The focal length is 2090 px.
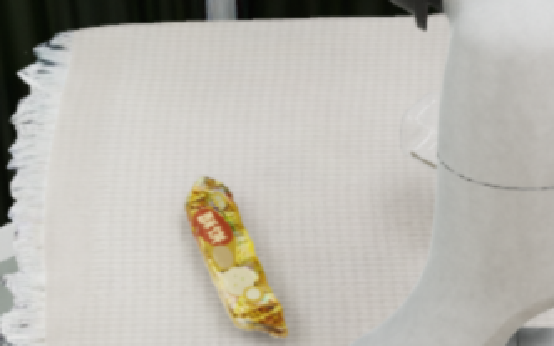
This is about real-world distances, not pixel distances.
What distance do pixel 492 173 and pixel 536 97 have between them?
56 mm

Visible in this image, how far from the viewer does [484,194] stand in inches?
50.77

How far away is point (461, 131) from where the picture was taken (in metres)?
1.29

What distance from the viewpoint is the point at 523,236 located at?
1294 mm

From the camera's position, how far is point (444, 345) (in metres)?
1.34

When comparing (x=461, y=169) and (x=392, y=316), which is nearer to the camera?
(x=461, y=169)

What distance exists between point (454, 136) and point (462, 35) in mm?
63

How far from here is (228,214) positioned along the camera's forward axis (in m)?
2.02

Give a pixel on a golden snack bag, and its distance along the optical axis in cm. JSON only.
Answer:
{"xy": [260, 308], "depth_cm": 192.9}

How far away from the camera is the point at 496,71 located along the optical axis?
1.26 m

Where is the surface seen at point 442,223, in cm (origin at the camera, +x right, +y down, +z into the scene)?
(10.5, 3.2, 133.0)

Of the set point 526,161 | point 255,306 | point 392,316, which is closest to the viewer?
point 526,161

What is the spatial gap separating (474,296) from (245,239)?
0.69 metres

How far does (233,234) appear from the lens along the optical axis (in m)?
2.00

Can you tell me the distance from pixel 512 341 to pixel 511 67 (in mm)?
220

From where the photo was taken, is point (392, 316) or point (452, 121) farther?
point (392, 316)

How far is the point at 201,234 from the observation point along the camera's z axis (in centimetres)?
200.3

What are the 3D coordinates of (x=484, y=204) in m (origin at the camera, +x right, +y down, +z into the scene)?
(0.128, 0.020, 1.293)
